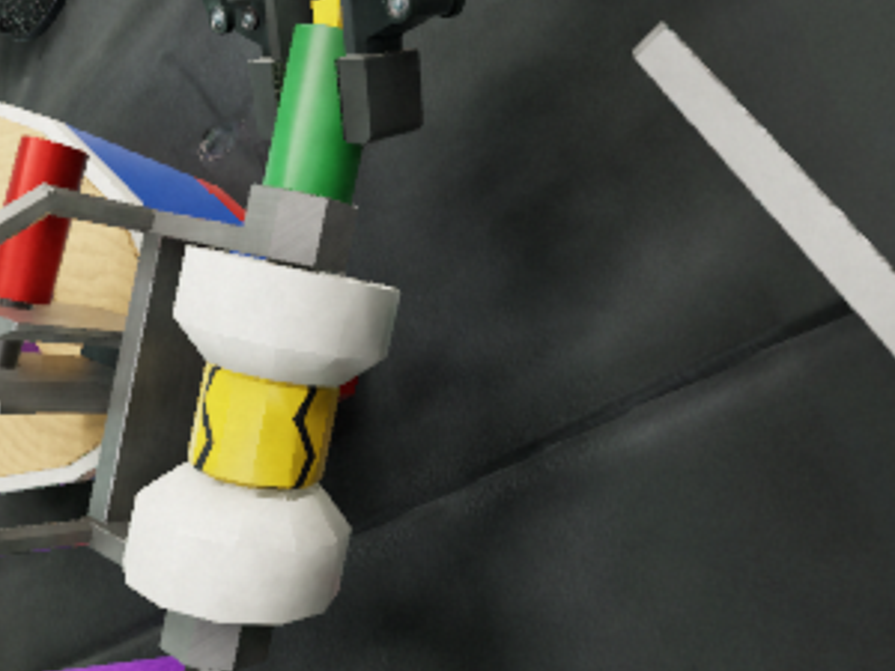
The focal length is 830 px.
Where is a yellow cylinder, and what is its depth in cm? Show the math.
Location: (284, 430)
Endpoints: (194, 419), (327, 442)
Size in the image = sqrt((327 - 194)^2 + (442 - 419)^2) = 135 px
Physical size: about 3.0 cm
Depth = focal length * physical size / size in the image = 830 * 3.0 / 135 = 18.4 cm
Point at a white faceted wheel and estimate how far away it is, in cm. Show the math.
Location: (296, 562)
Endpoints: (128, 530), (342, 565)
Size in the image = sqrt((342 - 128)^2 + (565 - 530)^2) = 217 px
Physical size: about 4.7 cm
Depth = focal length * physical size / size in the image = 830 * 4.7 / 217 = 18.0 cm
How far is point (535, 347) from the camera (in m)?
0.266
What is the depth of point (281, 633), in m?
0.319
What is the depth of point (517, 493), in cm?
26.3
